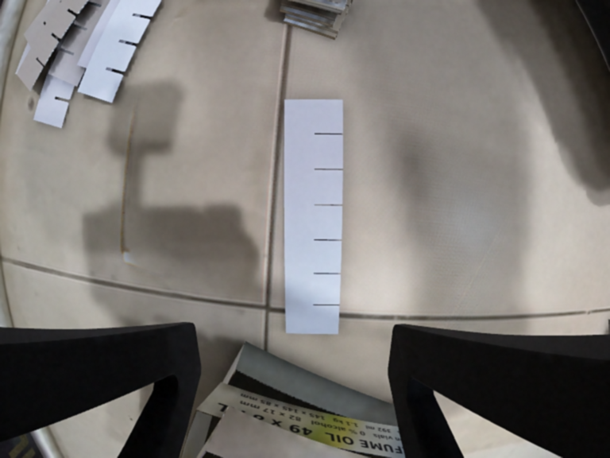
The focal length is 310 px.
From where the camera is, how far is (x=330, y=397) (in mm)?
181

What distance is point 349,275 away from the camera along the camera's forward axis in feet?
0.619

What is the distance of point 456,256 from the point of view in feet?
0.611

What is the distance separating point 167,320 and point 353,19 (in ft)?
0.762

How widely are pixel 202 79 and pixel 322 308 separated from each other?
16.0 centimetres

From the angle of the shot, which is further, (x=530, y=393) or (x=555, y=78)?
(x=555, y=78)

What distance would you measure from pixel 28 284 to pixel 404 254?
30.5 centimetres

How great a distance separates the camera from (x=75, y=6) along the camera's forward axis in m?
0.135

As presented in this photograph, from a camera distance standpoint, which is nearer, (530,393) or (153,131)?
(530,393)

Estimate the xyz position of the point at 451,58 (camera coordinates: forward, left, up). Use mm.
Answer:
(166, -94, 109)

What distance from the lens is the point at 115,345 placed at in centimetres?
3.7

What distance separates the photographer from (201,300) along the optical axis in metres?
0.193

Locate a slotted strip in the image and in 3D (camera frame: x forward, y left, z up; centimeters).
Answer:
(125, 20), at (15.1, 11.9, 13.8)

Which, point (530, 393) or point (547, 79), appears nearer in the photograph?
point (530, 393)

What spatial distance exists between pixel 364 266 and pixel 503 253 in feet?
0.332

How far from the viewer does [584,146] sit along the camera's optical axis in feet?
0.562

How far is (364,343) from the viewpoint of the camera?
196mm

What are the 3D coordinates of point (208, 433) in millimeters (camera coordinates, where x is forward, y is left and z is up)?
(172, 64, -137)
